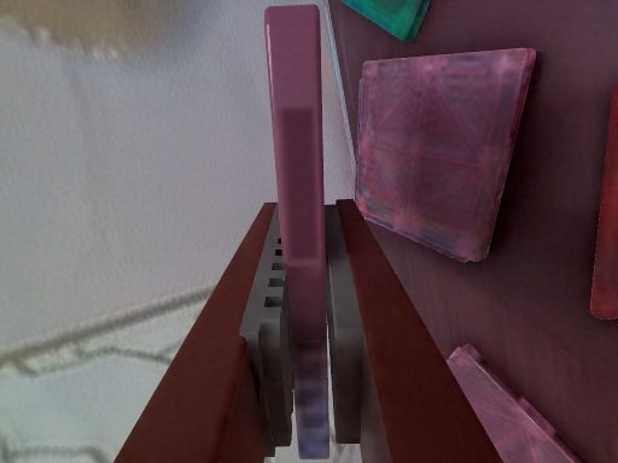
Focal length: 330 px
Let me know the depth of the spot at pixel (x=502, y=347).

around 6 inches

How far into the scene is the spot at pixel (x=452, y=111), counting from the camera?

around 5 inches

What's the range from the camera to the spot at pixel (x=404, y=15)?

around 5 inches

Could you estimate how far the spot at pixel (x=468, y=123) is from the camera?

around 5 inches

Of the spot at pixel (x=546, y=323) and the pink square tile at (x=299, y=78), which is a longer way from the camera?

the spot at pixel (x=546, y=323)

